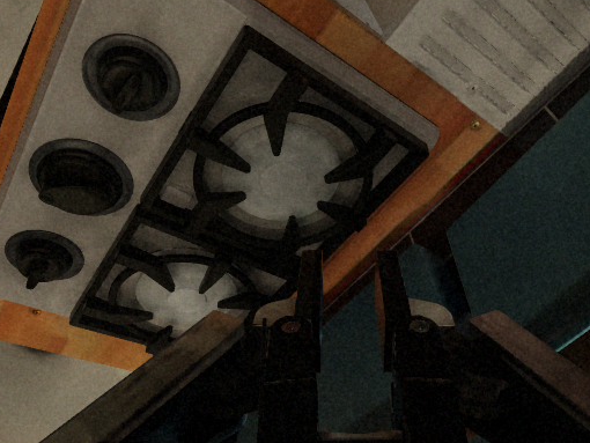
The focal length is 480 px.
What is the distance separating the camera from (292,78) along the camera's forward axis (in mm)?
258

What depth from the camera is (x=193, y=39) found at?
26.2 cm

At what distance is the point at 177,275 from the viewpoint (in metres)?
0.372

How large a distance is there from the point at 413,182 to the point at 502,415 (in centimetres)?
24.6

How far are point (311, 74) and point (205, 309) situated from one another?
0.219m

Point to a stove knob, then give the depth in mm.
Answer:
(125, 68), 254 mm

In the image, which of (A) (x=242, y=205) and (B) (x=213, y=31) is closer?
(B) (x=213, y=31)

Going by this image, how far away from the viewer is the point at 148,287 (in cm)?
37.9

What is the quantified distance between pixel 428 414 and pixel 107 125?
0.260 m

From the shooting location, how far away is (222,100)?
11.24 inches

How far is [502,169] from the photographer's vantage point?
0.320m

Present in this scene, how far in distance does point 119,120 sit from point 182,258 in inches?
4.19

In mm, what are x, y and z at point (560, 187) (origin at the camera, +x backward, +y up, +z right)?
(-235, 17, 135)

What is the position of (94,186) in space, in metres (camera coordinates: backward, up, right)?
(-0.299, 0.021, -0.120)

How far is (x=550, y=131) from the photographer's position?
0.852ft

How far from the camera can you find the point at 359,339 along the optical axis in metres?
0.324

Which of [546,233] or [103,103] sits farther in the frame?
[103,103]

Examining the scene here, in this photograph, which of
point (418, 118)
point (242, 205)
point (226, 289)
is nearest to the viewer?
point (418, 118)
